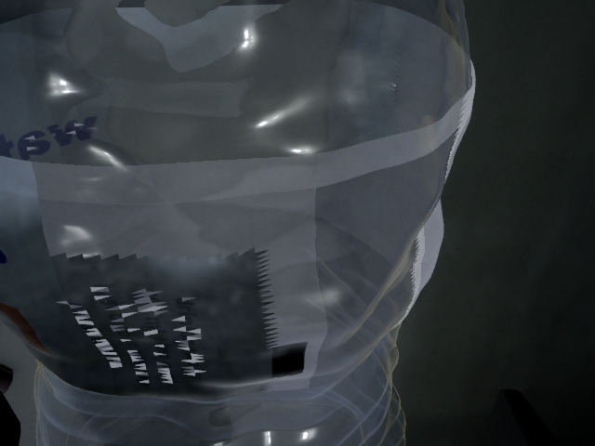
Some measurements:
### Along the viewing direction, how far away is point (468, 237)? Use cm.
16.0cm

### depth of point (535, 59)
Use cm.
12.6cm

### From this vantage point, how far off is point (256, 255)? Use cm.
8.7cm

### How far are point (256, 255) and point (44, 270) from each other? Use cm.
3.0cm

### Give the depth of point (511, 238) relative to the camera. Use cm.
16.1cm

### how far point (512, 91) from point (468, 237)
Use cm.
4.2cm

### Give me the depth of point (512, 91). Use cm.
13.1cm

